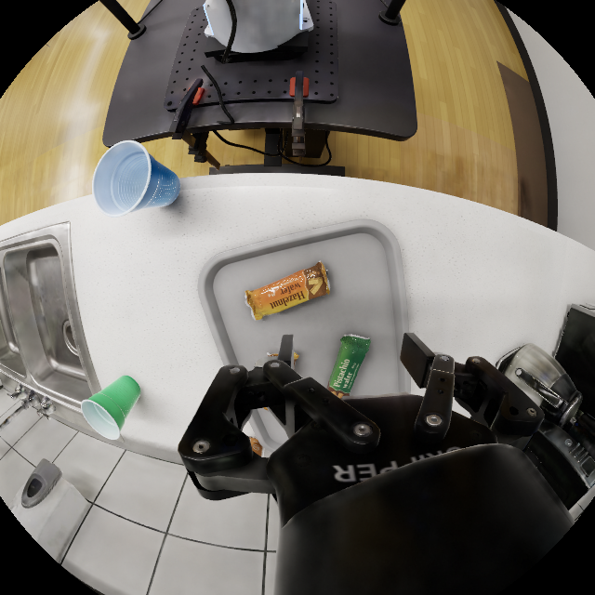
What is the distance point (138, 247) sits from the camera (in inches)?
13.41

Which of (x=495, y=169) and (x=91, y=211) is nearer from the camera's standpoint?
(x=91, y=211)

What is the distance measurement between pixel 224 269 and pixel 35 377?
801 mm

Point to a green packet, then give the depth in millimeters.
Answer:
(349, 350), 363 millimeters

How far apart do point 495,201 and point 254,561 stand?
1910mm

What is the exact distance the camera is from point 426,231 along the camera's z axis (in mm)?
344

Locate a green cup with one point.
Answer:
(107,422)

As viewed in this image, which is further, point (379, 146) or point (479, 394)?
point (379, 146)

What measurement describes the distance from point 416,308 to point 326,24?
0.564 m

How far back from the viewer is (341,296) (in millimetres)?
366

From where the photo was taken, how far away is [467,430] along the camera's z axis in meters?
0.065

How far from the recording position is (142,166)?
266 mm

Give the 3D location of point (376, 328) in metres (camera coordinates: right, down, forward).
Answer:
(0.127, 0.050, 0.381)

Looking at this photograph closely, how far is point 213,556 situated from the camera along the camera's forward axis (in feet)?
0.840

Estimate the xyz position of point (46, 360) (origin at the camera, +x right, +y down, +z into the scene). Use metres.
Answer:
(-0.855, 0.214, 0.508)

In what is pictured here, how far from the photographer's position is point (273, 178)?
1.054 feet

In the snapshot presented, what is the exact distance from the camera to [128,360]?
395 mm

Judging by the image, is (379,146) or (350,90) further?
(379,146)

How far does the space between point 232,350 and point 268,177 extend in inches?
10.76

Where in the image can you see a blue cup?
(129, 172)

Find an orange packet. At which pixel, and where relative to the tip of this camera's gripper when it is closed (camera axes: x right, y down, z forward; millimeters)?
(260, 305), offset (-86, -20, 171)
